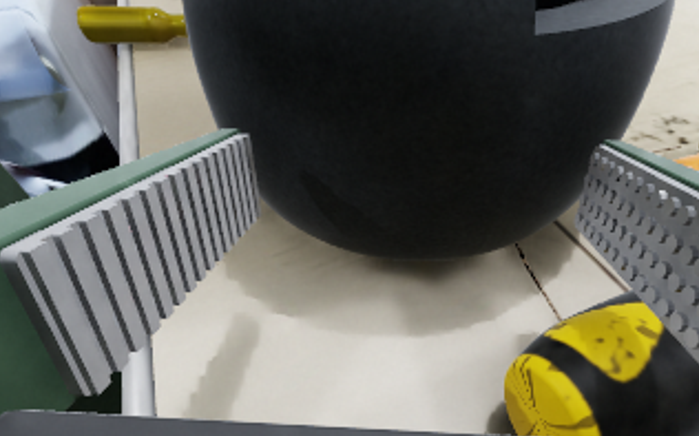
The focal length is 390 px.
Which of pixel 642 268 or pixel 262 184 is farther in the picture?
pixel 262 184

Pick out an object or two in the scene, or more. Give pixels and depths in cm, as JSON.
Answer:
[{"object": "yellow-handled screwdriver", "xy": [164, 25], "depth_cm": 31.5}]

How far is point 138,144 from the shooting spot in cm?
22.6

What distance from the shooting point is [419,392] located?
0.368 feet

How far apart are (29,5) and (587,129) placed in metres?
0.823

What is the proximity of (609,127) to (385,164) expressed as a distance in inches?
2.56

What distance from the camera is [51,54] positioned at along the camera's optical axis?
0.688 metres

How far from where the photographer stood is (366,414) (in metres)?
0.109

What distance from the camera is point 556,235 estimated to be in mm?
157

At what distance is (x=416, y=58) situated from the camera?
0.088m

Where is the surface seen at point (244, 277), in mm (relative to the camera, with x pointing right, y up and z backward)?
(-39, -24, -152)

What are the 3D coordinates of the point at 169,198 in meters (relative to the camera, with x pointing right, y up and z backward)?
(-0.030, 0.002, -0.072)

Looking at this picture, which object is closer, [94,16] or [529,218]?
[529,218]

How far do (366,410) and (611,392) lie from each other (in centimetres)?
6.6

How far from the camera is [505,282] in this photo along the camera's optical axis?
0.141m

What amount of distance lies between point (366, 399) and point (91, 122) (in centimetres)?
82.3

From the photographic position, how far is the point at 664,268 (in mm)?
61

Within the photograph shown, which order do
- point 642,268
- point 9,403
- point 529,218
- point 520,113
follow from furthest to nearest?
point 529,218 → point 520,113 → point 642,268 → point 9,403
